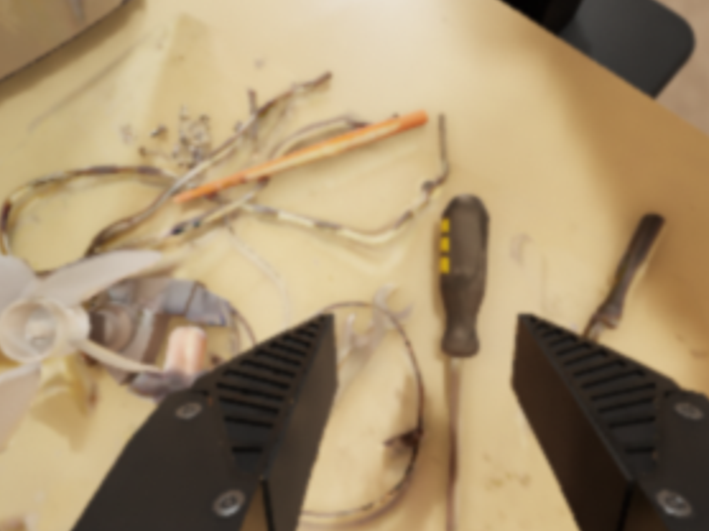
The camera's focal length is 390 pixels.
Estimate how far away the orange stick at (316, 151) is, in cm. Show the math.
Actual size: about 17.6 cm
Edge pixels: (173, 199), (427, 115)
Size in pixels = sqrt((427 - 173)^2 + (199 - 115)^2) = 268 px
Distance = focal length * actual size / size in pixels = 390 * 17.6 / 268 = 25.6 cm
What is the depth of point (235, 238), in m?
0.254
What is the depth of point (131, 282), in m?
0.229
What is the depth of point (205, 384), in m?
0.089
